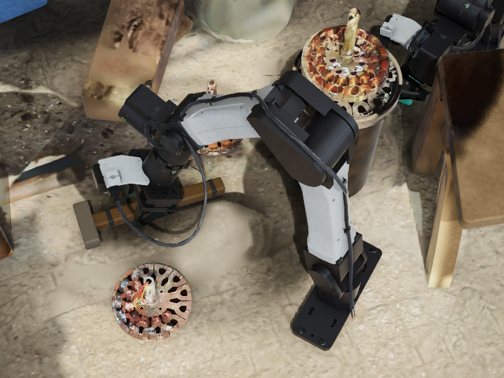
is the rusty slotted disc located at (153, 307) thinner than 0.3 metres across
Write 1 for yes and 0 for no.
Answer:
1
How far away from the viewer does the hammer located at (91, 235) sit? Measure in m. Roughly is fine.
Answer:
It's roughly 1.5 metres from the lens.
So how far away from us is the small stator located at (361, 69) in this picture? Measure in m. Roughly is fine.
Answer:
Its depth is about 1.4 metres.
